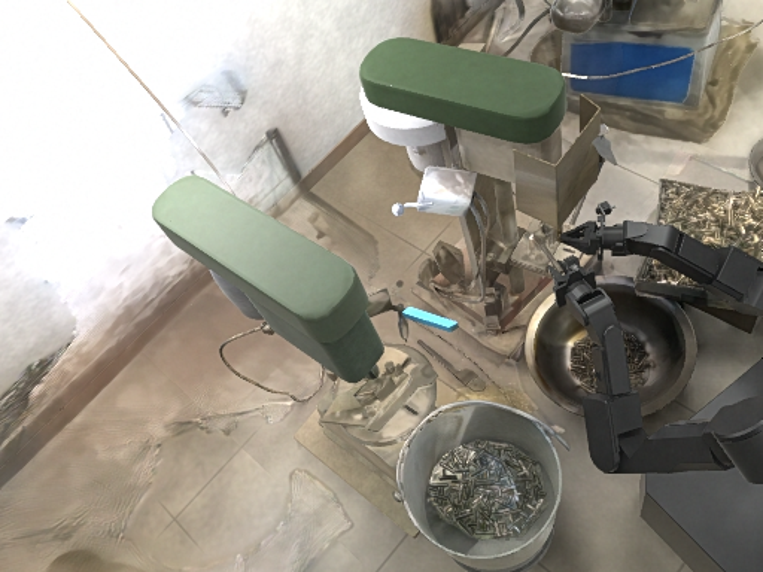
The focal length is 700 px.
Measure the width of the grey bucket at [443, 432] from the image. (in m) Round it.
Answer: 0.4
closer to camera: the grey bucket at [443, 432] or the green press machine at [483, 100]?
Answer: green press machine
how far is it the grey bucket at [443, 432] to the green press machine at [483, 100]
(in m) Round it.
Answer: 0.9
